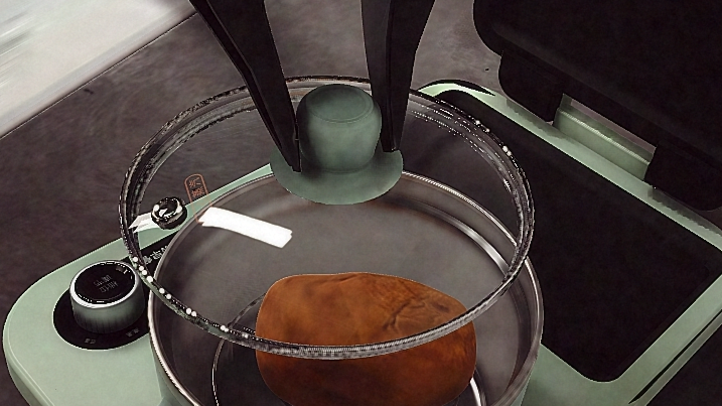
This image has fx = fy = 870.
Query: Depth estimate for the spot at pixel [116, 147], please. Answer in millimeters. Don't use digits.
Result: six hundred thirty-seven millimetres
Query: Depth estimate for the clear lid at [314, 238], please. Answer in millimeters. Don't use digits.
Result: three hundred millimetres
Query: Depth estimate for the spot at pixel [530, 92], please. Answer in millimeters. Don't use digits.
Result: five hundred eighty-one millimetres
